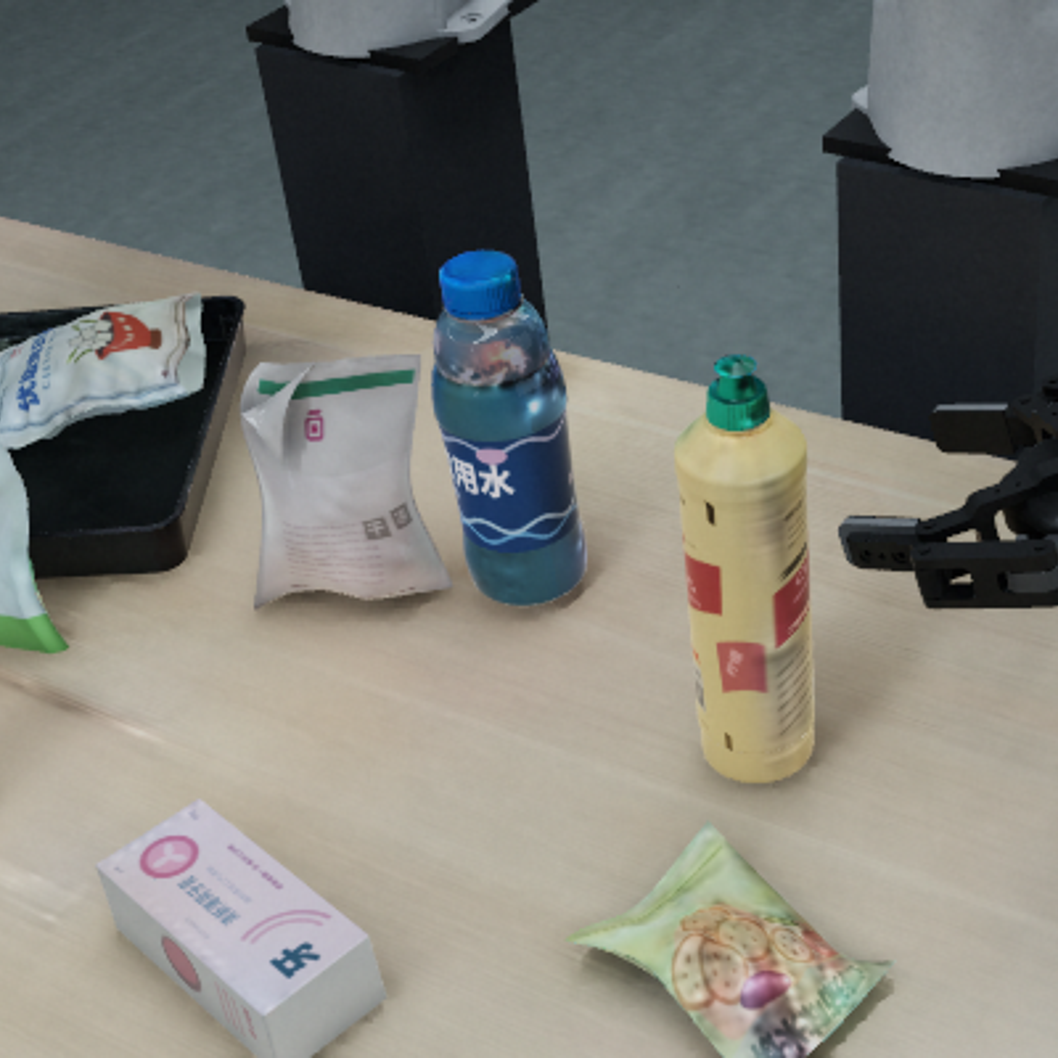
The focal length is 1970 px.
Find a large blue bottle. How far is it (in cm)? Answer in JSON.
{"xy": [527, 538], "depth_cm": 108.6}
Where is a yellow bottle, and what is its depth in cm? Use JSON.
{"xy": [747, 654], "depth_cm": 93.5}
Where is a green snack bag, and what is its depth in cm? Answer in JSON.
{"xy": [768, 969], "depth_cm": 86.1}
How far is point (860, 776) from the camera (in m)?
0.99
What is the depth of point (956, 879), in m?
0.93
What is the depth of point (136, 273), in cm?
149.5
